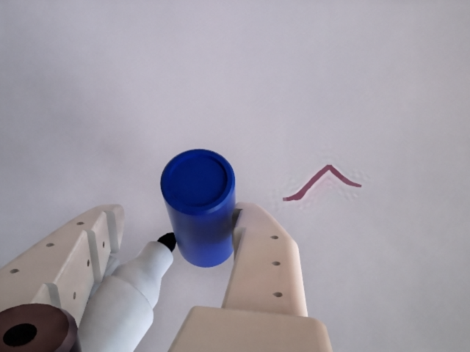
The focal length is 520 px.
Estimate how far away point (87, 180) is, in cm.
18.4
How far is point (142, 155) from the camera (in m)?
0.19
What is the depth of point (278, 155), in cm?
19.0
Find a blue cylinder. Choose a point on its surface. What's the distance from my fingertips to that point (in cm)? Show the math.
Where the fingertips would meet: pixel (230, 214), depth ≈ 13.6 cm
Blue cylinder: pixel (200, 224), depth ≈ 11.4 cm
Forward = object depth - fingertip depth = 11.4 - 13.6 = -2.2 cm
Right of the fingertips ≈ -0.6 cm
Down from the fingertips ≈ 0.1 cm
Straight-line distance = √(forward² + right² + down²) = √((-2.2)² + (-0.6)² + 0.1²) = 2.3 cm
